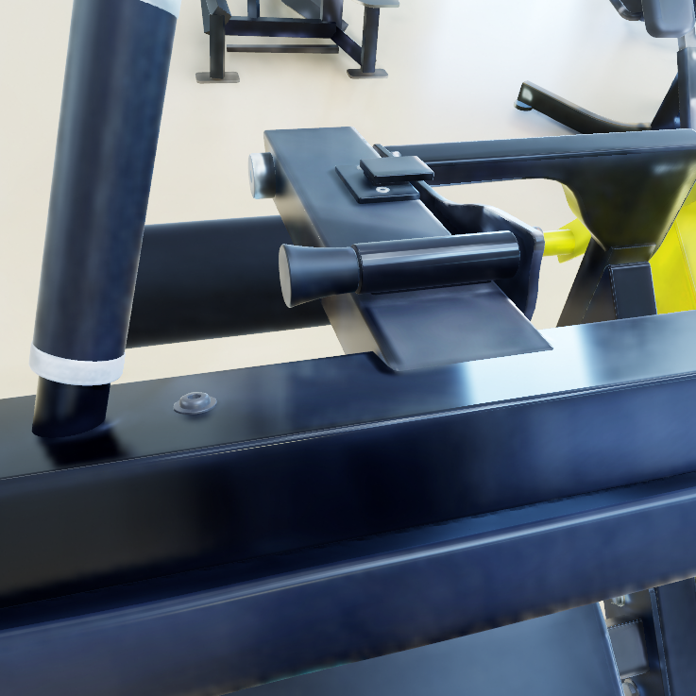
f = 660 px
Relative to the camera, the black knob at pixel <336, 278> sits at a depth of 31.6 cm.
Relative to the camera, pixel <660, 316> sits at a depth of 34.8 cm.
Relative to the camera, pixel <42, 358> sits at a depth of 22.6 cm.
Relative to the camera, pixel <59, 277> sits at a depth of 21.9 cm.
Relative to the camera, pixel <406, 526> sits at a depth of 25.6 cm.
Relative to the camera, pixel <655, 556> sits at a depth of 27.9 cm.
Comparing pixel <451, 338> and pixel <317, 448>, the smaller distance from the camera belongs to pixel <317, 448>.
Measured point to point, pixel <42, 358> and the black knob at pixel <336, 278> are 13.9 cm apart.
